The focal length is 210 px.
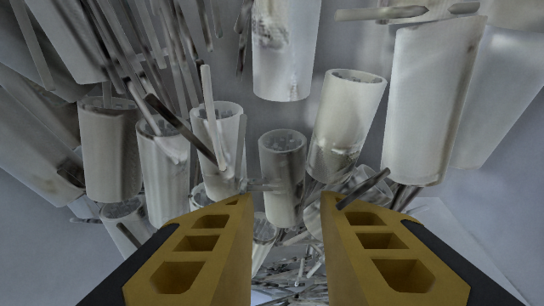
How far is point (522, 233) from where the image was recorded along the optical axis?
7.2cm

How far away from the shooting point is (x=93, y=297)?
0.04 metres

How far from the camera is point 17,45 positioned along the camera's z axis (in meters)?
0.06

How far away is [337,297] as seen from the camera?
0.06m

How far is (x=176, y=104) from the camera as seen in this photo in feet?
0.30

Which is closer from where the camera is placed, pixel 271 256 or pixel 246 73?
pixel 246 73

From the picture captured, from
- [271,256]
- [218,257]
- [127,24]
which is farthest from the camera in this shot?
[271,256]

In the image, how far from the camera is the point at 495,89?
63mm

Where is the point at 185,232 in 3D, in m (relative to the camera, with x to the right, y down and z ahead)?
(-0.026, 0.024, 0.063)

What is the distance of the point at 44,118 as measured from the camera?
0.09 m

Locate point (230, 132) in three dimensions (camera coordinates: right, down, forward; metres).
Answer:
(-0.015, -0.008, 0.077)

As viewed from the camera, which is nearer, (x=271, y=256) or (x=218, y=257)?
(x=218, y=257)

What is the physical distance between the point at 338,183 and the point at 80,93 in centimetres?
10.7

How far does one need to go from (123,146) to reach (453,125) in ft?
0.38

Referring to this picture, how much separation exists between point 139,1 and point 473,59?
96 millimetres

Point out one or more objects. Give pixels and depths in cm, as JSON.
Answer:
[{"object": "cylindrical tube", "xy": [291, 152], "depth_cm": 7.9}]

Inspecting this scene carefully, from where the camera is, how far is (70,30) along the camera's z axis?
0.06 metres

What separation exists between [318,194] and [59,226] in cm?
14.7
